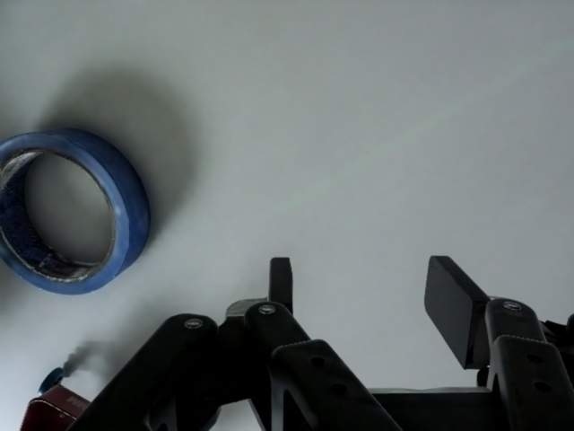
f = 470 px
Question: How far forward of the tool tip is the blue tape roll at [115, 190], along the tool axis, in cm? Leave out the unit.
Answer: 9

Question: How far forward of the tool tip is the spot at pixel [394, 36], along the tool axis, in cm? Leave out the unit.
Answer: 8

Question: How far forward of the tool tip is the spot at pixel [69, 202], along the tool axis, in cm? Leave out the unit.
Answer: 12

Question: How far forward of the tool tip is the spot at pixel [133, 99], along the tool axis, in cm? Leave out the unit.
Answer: 11

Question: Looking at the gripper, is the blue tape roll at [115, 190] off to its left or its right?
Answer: left

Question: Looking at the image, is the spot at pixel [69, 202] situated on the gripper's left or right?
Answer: left

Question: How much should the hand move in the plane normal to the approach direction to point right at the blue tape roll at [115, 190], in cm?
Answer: 11 to the left / 1 up

